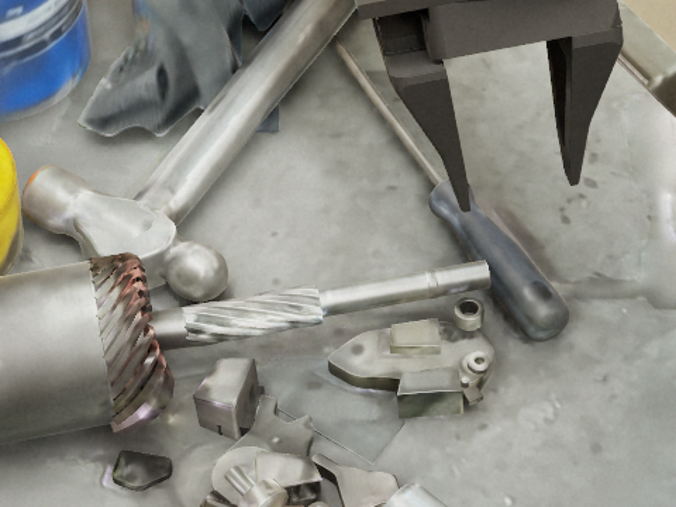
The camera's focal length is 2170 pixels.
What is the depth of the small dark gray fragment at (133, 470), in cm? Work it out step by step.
Physical span ≈ 2.4 cm
Endpoints: (114, 467), (170, 476)
Span in the image = √((170 - 114)² + (476 - 467)²) = 57 px
Depth = focal length · physical span / span in the image = 2170 · 2.4 / 57 = 91.4 cm
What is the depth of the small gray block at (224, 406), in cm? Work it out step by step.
Physical span ≈ 3.4 cm
Endpoints: (214, 432), (243, 359)
Span in the image = √((243 - 214)² + (432 - 359)²) = 79 px
Depth = focal length · physical span / span in the image = 2170 · 3.4 / 79 = 93.4 cm
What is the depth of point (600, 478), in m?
0.93
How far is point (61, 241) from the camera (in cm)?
102.1
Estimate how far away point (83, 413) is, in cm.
91.2
